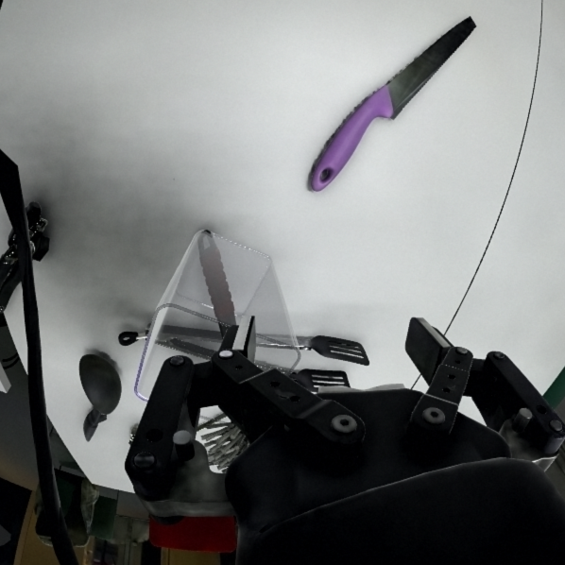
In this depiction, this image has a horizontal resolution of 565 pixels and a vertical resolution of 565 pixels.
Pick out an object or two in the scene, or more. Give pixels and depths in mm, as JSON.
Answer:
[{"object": "black plastic ladle", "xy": [99, 374], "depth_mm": 332}]

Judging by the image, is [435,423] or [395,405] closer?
[435,423]

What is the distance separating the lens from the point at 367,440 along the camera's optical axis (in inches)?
2.74

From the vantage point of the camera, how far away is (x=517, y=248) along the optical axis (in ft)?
1.243

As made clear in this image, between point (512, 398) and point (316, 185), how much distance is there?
0.260m

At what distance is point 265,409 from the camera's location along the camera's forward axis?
0.308 ft

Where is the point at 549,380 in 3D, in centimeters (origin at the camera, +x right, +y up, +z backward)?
(91.5, -33.1, -66.2)

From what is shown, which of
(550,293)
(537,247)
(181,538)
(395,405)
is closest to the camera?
(395,405)

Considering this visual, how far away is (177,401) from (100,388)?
13.29 inches

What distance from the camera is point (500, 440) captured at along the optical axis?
60 millimetres

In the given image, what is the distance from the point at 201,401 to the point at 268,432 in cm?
4.0

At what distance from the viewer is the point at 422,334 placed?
134 millimetres

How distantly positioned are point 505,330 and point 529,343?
0.515ft

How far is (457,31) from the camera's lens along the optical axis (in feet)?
0.705

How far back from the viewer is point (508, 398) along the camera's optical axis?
0.268ft

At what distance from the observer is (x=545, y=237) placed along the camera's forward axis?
0.377m

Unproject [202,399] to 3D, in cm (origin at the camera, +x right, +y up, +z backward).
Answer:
(-3.1, -4.5, -10.4)

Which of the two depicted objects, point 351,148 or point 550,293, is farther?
point 550,293
